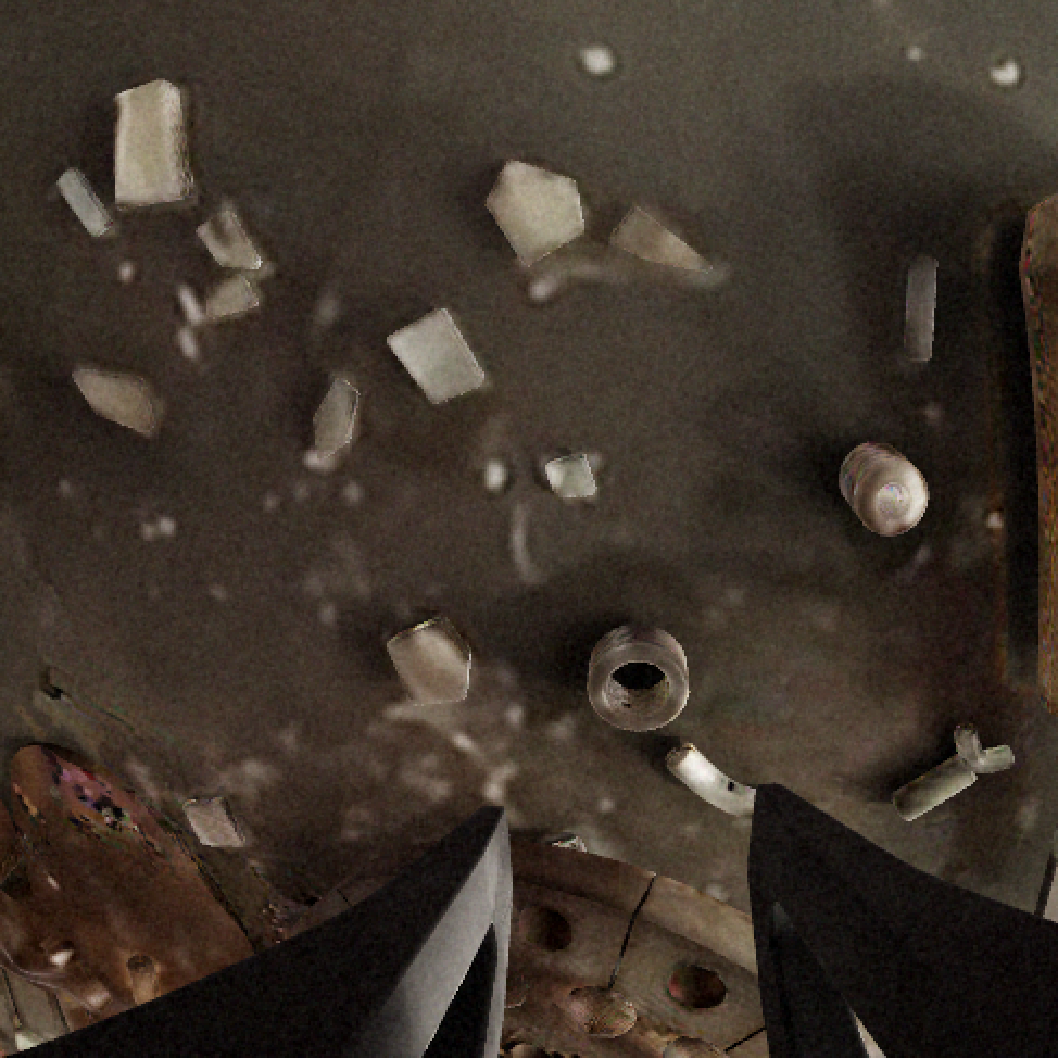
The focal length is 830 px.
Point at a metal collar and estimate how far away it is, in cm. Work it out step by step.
Position in the image: (633, 702)
Endpoints: (637, 623), (637, 729)
Span in pixels = 729 − 623 = 106 px
Physical span ≈ 1.7 cm
Distance from the camera = focal length × physical span ÷ span in pixels = 830 × 1.7 ÷ 106 = 13.3 cm
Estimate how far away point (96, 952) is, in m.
0.153
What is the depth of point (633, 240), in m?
0.118
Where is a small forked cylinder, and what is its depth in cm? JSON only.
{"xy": [926, 785], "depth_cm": 13.5}
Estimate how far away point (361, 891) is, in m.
0.129
